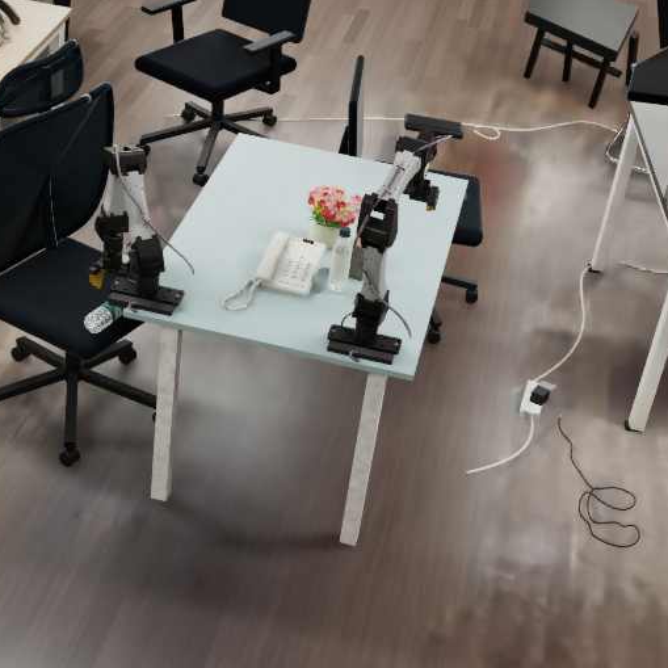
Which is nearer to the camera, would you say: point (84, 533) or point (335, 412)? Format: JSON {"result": "point (84, 533)"}
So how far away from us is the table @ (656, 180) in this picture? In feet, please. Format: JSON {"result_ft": 15.9}
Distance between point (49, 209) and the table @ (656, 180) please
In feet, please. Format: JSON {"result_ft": 6.9}
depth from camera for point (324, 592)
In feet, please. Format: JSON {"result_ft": 13.0}
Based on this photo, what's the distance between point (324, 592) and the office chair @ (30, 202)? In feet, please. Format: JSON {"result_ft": 5.1}
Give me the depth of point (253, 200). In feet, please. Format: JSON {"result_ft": 14.3}
